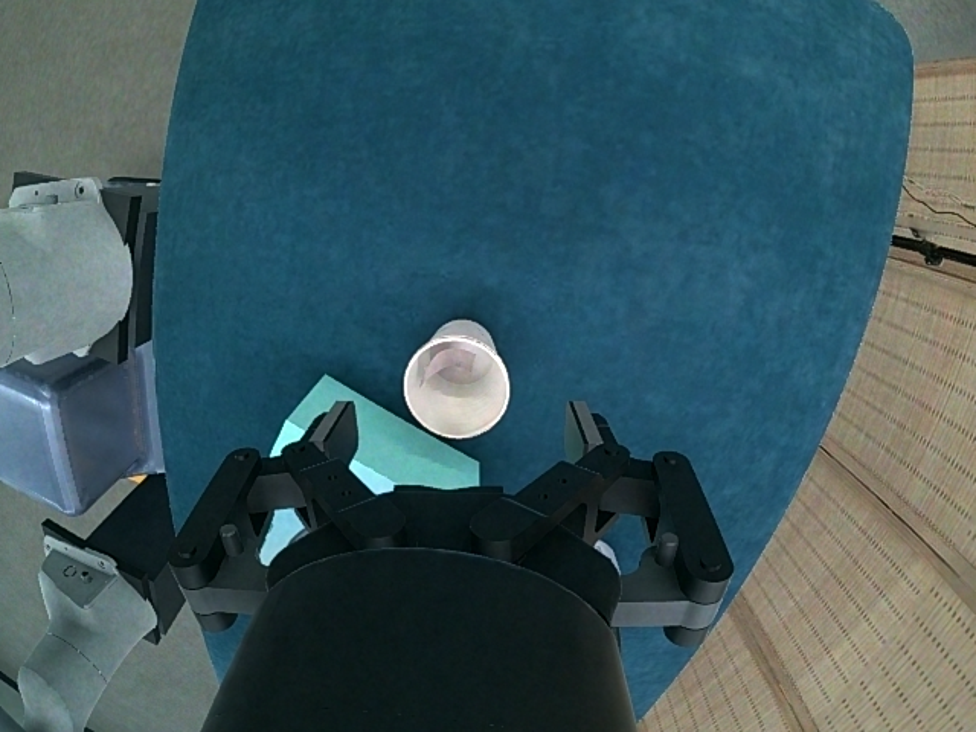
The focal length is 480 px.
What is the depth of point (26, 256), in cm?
24.5
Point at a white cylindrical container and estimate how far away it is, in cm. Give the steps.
Pixel: (455, 410)
Endpoints: (421, 422), (495, 347)
Size in the image = sqrt((495 - 421)^2 + (422 - 347)^2) = 105 px
Real size ≈ 7.4 cm
Distance = focal length * real size / size in the image = 480 * 7.4 / 105 = 33.8 cm
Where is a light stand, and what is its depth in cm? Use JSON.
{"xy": [929, 250], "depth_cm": 53.5}
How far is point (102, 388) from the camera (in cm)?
49.7
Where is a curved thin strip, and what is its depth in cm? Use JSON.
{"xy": [452, 360], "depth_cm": 39.1}
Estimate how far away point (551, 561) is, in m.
0.102
